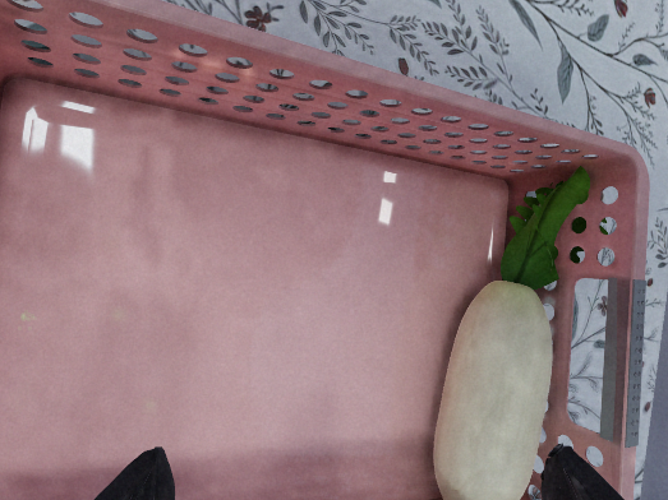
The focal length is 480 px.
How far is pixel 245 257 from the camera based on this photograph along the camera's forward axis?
0.745 feet

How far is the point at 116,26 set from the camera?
0.14 metres

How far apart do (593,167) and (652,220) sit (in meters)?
0.17

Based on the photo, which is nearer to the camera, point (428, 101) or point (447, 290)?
point (428, 101)

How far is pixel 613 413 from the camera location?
0.23m

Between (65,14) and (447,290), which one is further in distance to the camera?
(447,290)

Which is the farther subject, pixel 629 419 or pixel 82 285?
pixel 629 419

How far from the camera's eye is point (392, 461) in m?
0.27

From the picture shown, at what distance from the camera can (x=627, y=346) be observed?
9.04 inches

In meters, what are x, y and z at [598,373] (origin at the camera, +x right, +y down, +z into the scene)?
(0.192, 0.088, 0.347)

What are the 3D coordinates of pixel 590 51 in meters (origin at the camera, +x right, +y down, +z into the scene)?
(0.187, -0.145, 0.334)

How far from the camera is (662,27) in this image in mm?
371

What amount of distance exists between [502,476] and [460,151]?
6.41 inches

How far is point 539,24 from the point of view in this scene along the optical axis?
31.1 centimetres

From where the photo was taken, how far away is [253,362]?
0.23m

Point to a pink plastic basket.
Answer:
(309, 295)

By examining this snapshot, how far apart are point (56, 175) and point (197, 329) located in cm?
8.6

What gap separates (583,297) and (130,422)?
0.29m
